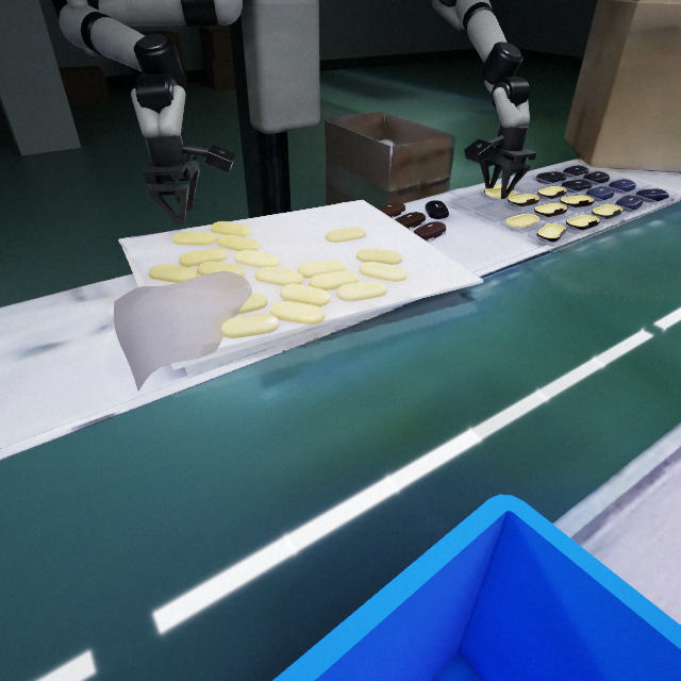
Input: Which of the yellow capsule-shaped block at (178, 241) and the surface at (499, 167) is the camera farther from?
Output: surface at (499, 167)
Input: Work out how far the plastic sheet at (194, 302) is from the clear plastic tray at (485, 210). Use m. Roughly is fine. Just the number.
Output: 0.73
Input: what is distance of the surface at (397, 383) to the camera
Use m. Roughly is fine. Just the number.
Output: 0.65
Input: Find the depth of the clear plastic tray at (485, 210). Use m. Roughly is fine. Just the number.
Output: 1.13
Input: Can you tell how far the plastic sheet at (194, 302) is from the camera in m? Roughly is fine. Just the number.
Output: 0.72
